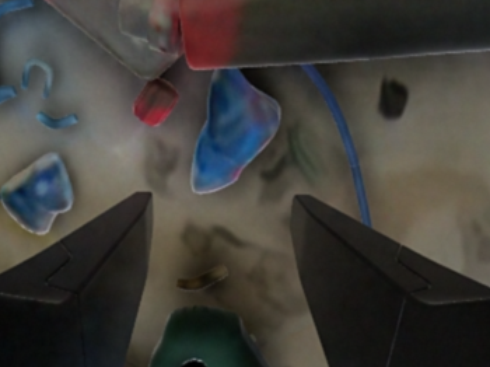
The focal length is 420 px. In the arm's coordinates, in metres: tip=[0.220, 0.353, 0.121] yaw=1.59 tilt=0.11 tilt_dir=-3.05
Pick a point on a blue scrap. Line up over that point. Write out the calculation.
Blue scrap: at (220, 163)
Going straight down, the gripper lands at: (219, 183)
Offset right in the picture ≈ 0.000 m
Offset up in the picture ≈ 0.007 m
Picture right, in the arm's axes = (cos(yaw), sin(yaw)) = (cos(1.59), sin(1.59)) = (-0.019, 1.000)
Picture up, in the arm's axes = (-sin(yaw), cos(yaw)) = (-1.000, -0.019)
Move = offset right × picture right + offset up × picture up = 0.000 × (-0.019, 1.000) + 0.007 × (-1.000, -0.019) = (-0.007, 0.000) m
Goal = tip + move = (0.220, 0.353) + (-0.007, 0.000) = (0.213, 0.353) m
Length of the move = √((-0.007)² + 0.000²) = 0.007 m
Lined up already (within 0.02 m)? 0.007 < 0.02, so yes
